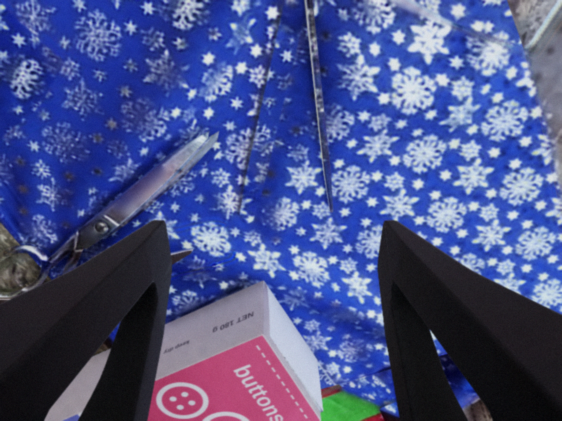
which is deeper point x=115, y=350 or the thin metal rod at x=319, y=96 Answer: the thin metal rod at x=319, y=96
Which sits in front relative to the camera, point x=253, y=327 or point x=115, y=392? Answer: point x=115, y=392
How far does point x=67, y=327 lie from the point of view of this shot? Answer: 6.6 centimeters
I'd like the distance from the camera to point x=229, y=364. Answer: 32.5 centimeters
